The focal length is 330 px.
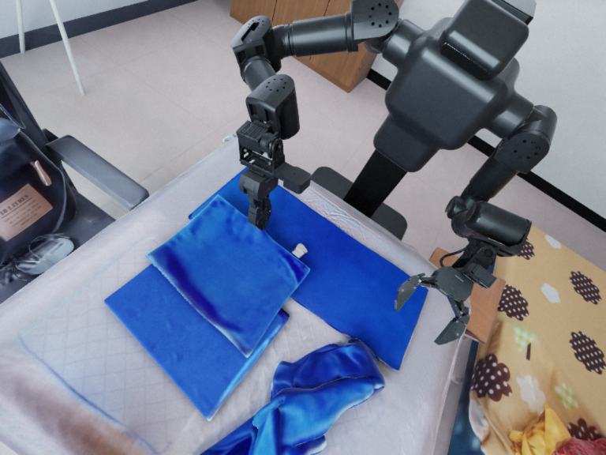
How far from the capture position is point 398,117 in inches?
36.05

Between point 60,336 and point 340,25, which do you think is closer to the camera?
point 60,336

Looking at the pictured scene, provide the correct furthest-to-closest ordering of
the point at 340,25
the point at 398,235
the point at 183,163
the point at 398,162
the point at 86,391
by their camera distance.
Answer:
the point at 183,163 → the point at 398,235 → the point at 398,162 → the point at 340,25 → the point at 86,391

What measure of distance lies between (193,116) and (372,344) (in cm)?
188.7

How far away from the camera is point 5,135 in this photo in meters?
0.862

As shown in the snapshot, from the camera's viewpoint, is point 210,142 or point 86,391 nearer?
point 86,391

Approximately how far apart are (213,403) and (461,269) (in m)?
0.606

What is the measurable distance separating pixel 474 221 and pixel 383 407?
19.44 inches

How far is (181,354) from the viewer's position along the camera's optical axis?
71.3 cm

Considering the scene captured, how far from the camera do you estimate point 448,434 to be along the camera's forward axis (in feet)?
5.092

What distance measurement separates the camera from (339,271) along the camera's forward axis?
0.962 m

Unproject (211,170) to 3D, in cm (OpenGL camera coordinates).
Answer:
(-28.2, 17.6, -101.8)

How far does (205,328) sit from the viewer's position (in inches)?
29.88

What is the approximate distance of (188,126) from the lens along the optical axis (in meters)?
2.103

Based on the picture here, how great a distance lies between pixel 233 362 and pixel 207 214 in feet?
1.280

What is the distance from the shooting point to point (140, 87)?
2.162m

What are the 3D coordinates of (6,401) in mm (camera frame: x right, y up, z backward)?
(-528, -310, -591)
